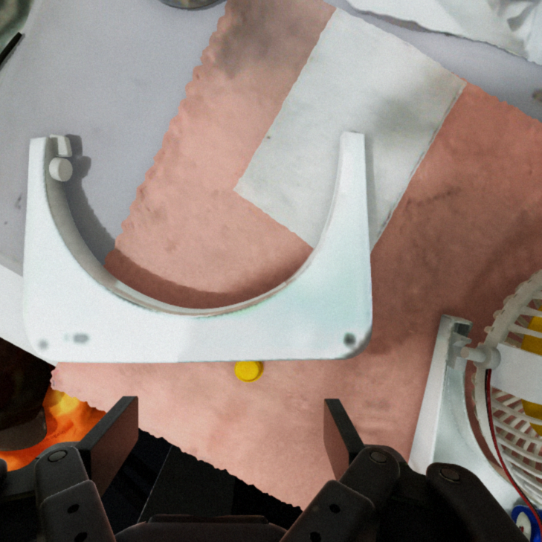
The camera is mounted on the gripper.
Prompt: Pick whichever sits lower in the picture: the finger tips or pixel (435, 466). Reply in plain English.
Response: Pixel (435, 466) is lower in the picture.

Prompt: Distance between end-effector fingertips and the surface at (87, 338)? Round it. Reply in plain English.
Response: approx 0.09 metres

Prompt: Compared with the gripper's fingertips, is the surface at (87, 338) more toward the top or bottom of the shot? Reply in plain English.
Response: The surface at (87, 338) is closer to the top edge than the gripper's fingertips.

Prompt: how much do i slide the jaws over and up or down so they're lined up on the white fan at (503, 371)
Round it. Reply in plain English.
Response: 0.14 metres to the right and 0.01 metres up in the end effector's frame.

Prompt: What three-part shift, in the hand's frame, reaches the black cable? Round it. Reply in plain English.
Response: 0.14 metres to the left, 0.21 metres up and 0.04 metres forward in the hand's frame.

